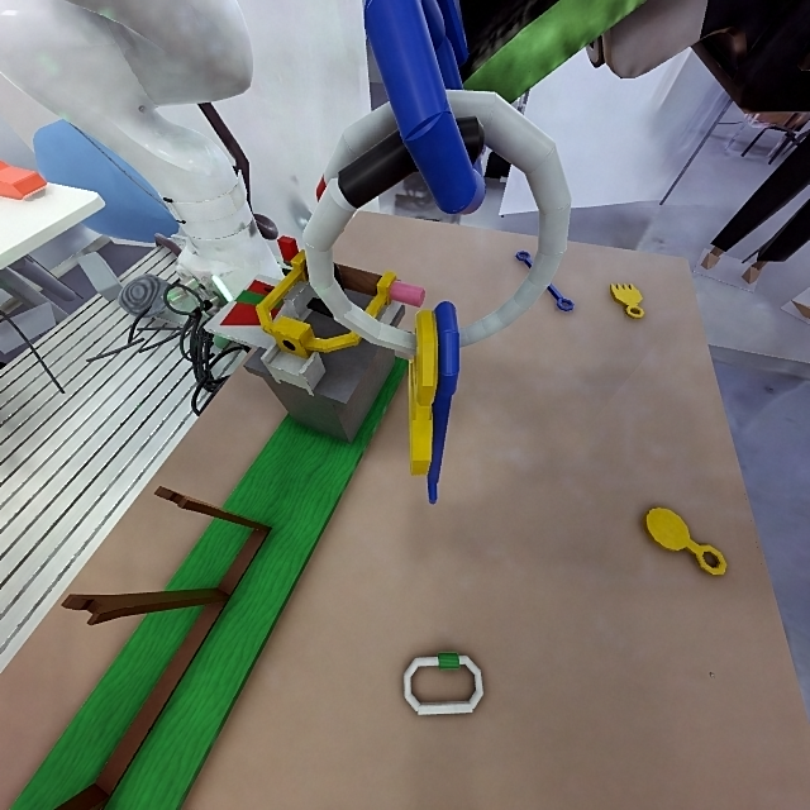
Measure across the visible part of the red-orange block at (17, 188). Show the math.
True size ≈ 6.9 cm
Opposite edges: (14, 199), (24, 169)
Size in the image = sqrt((24 - 14)^2 + (199 - 169)^2) = 32 px
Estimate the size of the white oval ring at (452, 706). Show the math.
True size ≈ 5.9 cm
Opposite edges: (403, 684), (481, 681)
Size in the image = sqrt((481 - 403)^2 + (684 - 681)^2) = 78 px
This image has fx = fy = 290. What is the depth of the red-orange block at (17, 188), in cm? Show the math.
Depth = focal length * true size / size in the image = 290 * 6.9 / 32 = 62.5 cm
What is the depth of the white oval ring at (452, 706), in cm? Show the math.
Depth = focal length * true size / size in the image = 290 * 5.9 / 78 = 21.9 cm
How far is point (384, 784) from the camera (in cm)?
19.9
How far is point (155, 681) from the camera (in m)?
0.220
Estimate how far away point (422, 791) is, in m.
0.197
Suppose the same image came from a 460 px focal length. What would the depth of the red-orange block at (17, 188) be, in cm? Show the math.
Depth = focal length * true size / size in the image = 460 * 6.9 / 32 = 99.2 cm
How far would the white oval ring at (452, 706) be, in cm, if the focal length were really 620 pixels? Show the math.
Depth = focal length * true size / size in the image = 620 * 5.9 / 78 = 46.9 cm
